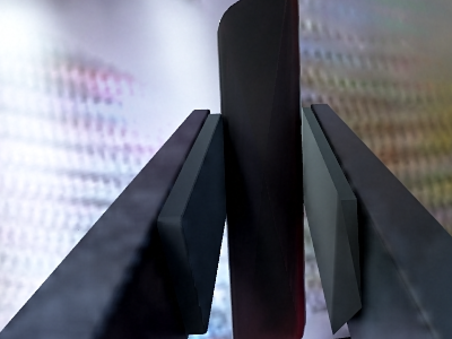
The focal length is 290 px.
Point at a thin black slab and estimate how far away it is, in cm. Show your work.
Location: (260, 251)
Edges: (224, 179), (302, 177)
Size in the image = √((302 − 224)² + (179 − 177)²) = 78 px
True size ≈ 1.9 cm
Distance = focal length × true size ÷ size in the image = 290 × 1.9 ÷ 78 = 7.1 cm
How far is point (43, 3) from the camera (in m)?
0.124
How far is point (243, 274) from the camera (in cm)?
6.9
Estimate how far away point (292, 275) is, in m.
0.069
